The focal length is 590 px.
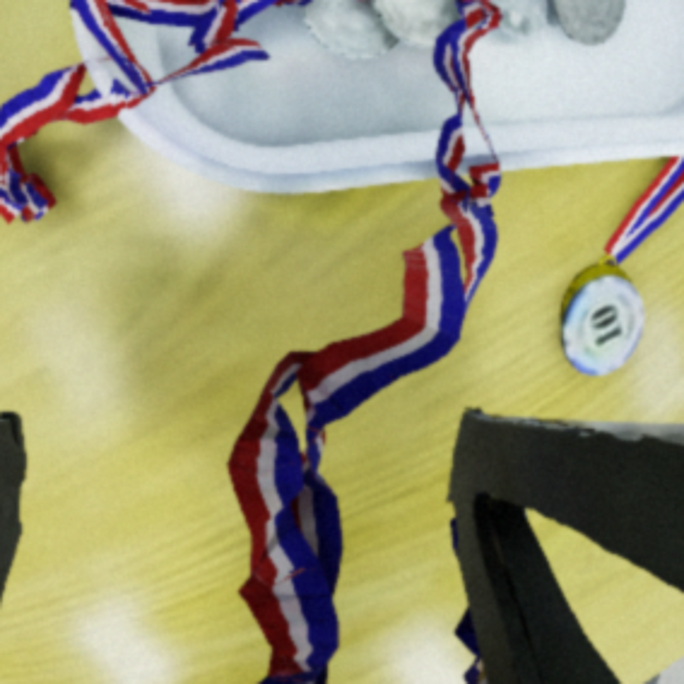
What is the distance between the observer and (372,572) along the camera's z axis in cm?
24.4

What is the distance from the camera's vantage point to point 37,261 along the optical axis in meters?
0.184

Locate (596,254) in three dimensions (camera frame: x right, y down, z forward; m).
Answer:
(0.101, -0.032, 0.218)

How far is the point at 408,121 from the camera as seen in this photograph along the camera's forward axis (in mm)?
190

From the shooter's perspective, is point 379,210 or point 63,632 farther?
point 63,632

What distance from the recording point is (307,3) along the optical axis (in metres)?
0.164

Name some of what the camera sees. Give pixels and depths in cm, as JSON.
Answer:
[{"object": "poker chip", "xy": [617, 323], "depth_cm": 22.1}]

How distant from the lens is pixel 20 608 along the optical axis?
0.226 meters

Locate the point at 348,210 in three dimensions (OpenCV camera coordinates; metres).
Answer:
(0.002, -0.044, 0.198)

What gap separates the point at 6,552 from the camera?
7.0 cm

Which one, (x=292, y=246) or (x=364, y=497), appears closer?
(x=292, y=246)

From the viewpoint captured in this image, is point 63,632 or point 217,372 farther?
point 63,632

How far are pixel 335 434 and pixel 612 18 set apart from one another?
19.0cm

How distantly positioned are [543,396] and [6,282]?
20.9 centimetres

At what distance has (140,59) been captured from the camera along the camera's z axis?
145 mm

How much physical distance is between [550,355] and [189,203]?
0.487 feet

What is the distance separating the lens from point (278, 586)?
0.228 ft
